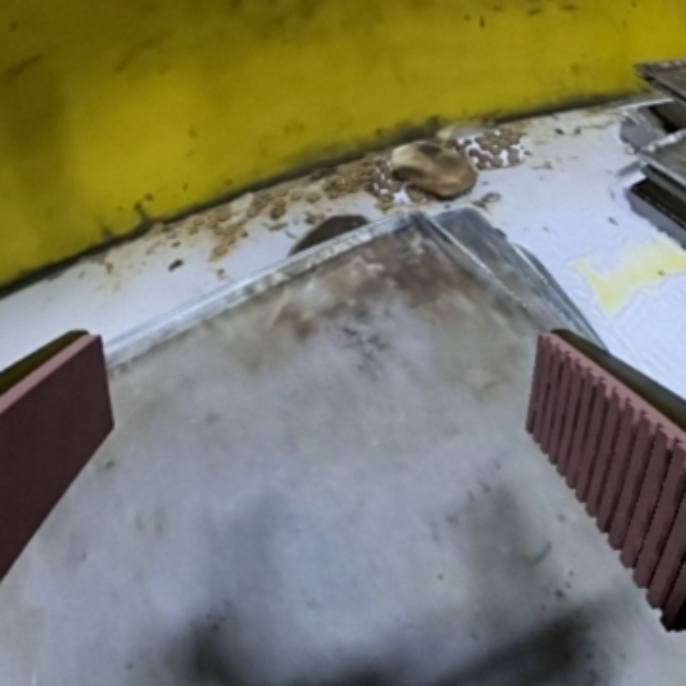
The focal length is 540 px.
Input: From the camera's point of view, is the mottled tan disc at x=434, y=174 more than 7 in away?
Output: Yes.
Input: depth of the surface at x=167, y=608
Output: 7.2 in.
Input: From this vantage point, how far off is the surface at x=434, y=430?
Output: 8.3 in.
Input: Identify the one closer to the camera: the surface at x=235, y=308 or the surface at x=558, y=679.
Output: The surface at x=558, y=679.
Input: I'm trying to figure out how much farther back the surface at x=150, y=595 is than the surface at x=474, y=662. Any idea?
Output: 1.4 in.
